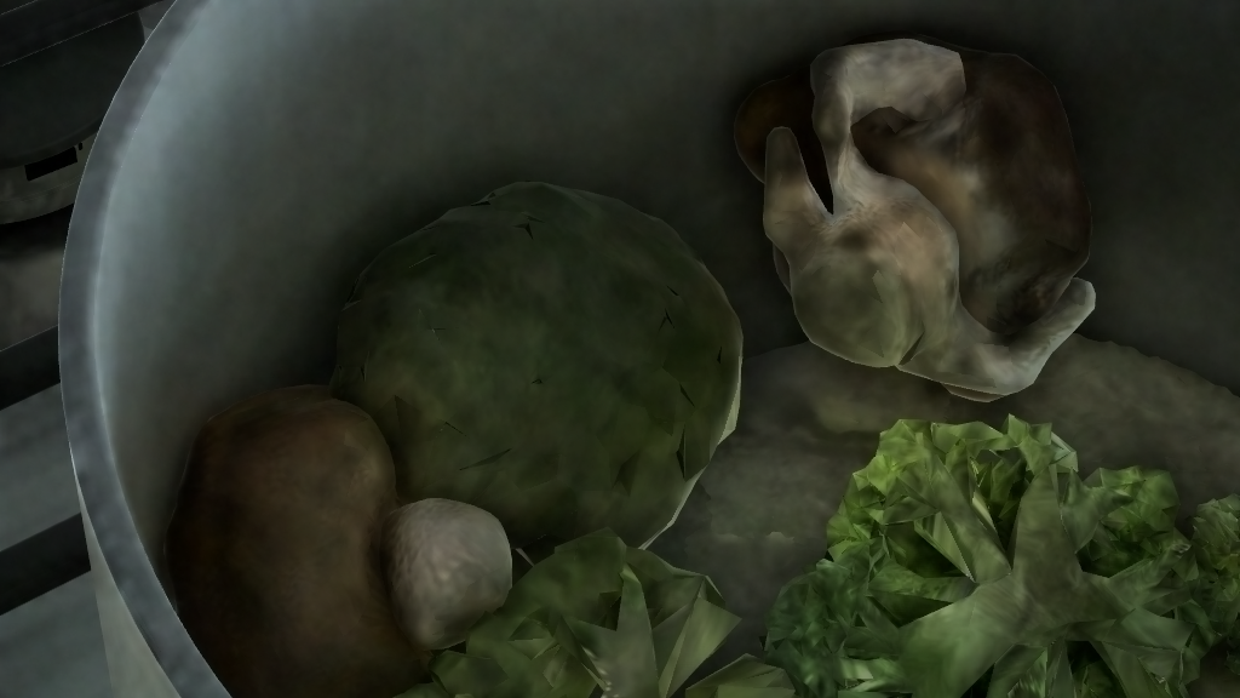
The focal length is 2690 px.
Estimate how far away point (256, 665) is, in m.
0.330
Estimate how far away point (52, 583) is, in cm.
39.9
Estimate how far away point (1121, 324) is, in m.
0.416
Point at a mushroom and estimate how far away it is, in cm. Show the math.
Position in the image: (884, 226)
Endpoints: (869, 34), (989, 402)
Apparent size = sqrt((989 - 869)**2 + (402 - 34)**2) = 387 px
True size ~ 5.6 cm
Depth = focal length * true size / apparent size = 2690 * 5.6 / 387 = 38.9 cm
